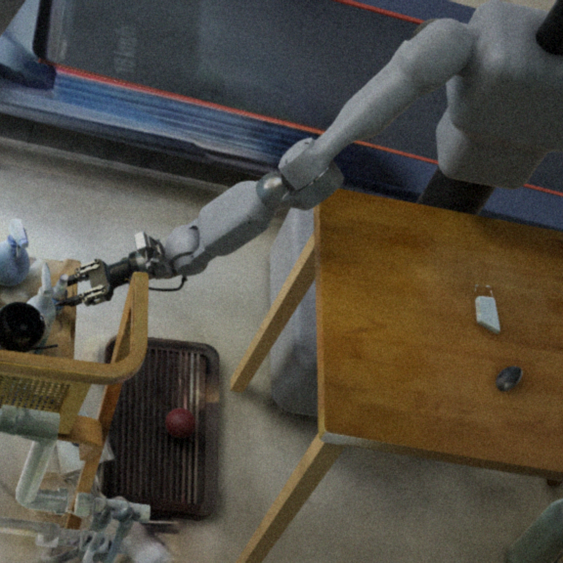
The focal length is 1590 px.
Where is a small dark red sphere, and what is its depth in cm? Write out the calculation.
Location: (181, 428)
Edge pixels: (170, 412), (191, 433)
Span in pixels = √((191 − 170)² + (433 − 412)²) = 30 px
Physical span ≈ 7.0 cm
Depth = focal length × physical span / span in pixels = 1590 × 7.0 / 30 = 371.0 cm
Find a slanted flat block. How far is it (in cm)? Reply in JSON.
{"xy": [487, 312], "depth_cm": 318.3}
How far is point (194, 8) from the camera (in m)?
4.176
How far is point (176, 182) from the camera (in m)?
4.052
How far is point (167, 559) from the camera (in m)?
3.543
